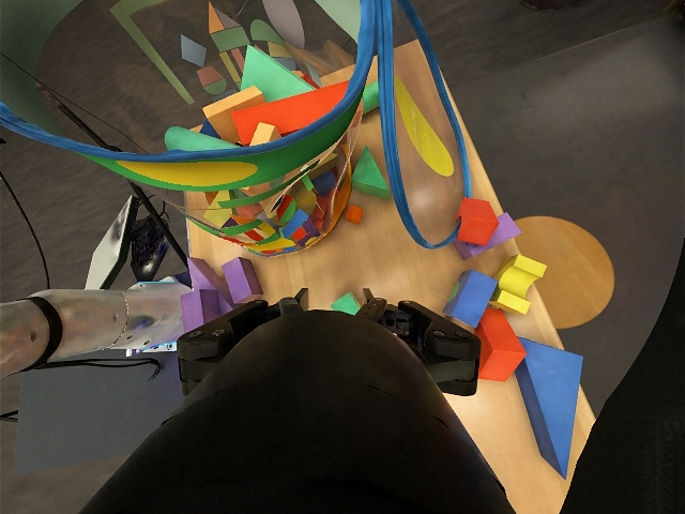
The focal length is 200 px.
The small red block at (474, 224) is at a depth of 0.276 metres.
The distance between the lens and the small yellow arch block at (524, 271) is 0.288 metres.
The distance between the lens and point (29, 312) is 0.267 metres.
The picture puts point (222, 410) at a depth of 0.028 metres.
